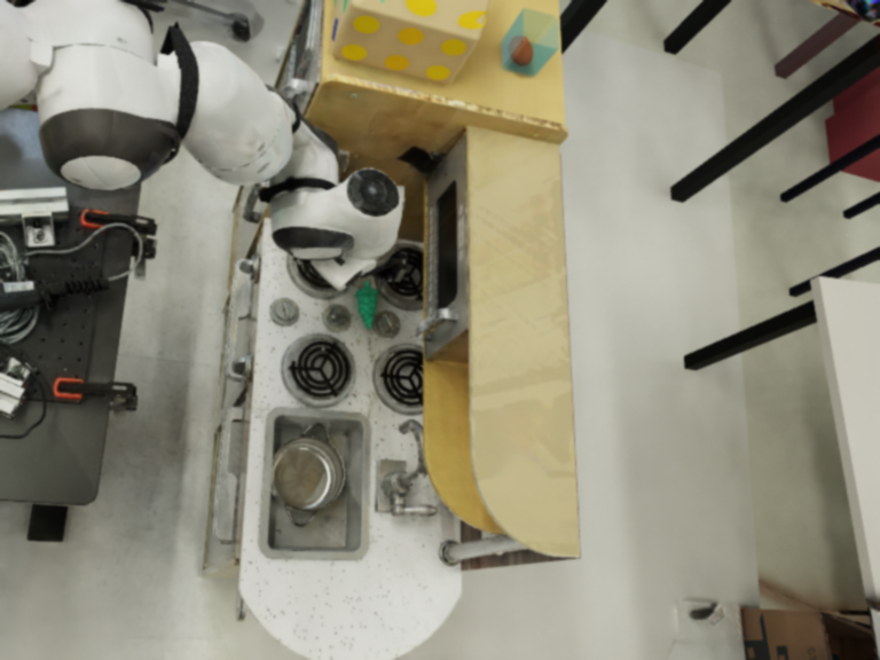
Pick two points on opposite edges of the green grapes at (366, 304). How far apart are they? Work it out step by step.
True size ≈ 8.6 cm
Edge pixels: (366, 281), (366, 328)
Size in the image = 328 - 281 = 47 px
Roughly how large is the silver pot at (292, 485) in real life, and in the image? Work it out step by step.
True size ≈ 13.1 cm
Edge pixels: (275, 498), (339, 454)
Size in the image = √((339 - 275)² + (498 - 454)²) = 78 px
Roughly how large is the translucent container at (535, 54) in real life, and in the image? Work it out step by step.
True size ≈ 9.8 cm
Edge pixels: (511, 72), (550, 15)
Size in the image = √((550 - 511)² + (72 - 15)²) = 69 px
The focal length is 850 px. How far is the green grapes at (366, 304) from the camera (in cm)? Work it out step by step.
Depth = focal length × true size / size in the image = 850 × 8.6 / 47 = 155.5 cm
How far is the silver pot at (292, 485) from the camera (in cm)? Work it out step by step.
Depth = focal length × true size / size in the image = 850 × 13.1 / 78 = 142.8 cm
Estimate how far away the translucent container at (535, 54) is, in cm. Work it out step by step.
Depth = focal length × true size / size in the image = 850 × 9.8 / 69 = 120.7 cm
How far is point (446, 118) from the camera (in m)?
1.247
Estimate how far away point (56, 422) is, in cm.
120.1
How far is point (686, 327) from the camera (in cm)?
256.9
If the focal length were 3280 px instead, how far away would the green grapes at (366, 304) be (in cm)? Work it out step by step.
Depth = focal length × true size / size in the image = 3280 × 8.6 / 47 = 600.2 cm
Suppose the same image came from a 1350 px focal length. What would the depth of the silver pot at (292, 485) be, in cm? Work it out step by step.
Depth = focal length × true size / size in the image = 1350 × 13.1 / 78 = 226.7 cm
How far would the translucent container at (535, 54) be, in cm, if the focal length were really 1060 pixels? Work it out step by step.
Depth = focal length × true size / size in the image = 1060 × 9.8 / 69 = 150.6 cm
